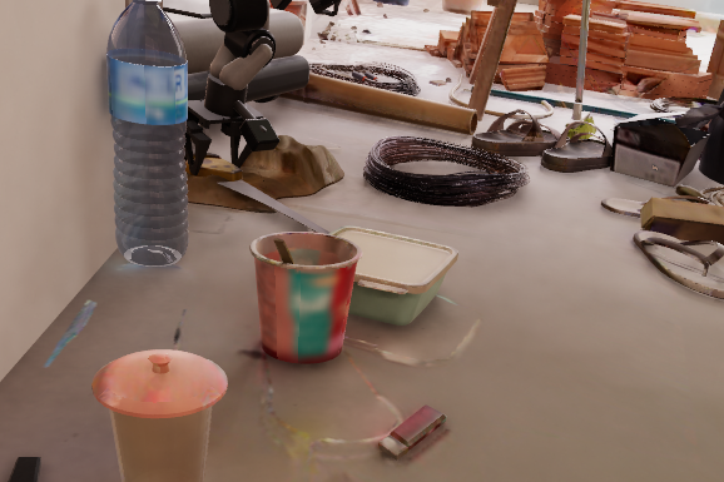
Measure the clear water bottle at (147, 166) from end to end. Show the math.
True span ≈ 29.2 cm
Endpoints: (146, 0), (148, 266)
Span in pixels = sqrt((148 - 146)^2 + (266 - 0)^2) = 266 px
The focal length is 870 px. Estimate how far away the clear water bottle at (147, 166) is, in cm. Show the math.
Depth = focal length * true span / span in pixels = 870 * 29.2 / 266 = 95.5 cm
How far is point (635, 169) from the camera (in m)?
1.757
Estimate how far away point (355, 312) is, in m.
0.986
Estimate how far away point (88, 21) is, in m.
0.894
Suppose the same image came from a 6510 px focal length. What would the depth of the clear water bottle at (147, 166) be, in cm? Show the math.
Depth = focal length * true span / span in pixels = 6510 * 29.2 / 266 = 714.6 cm
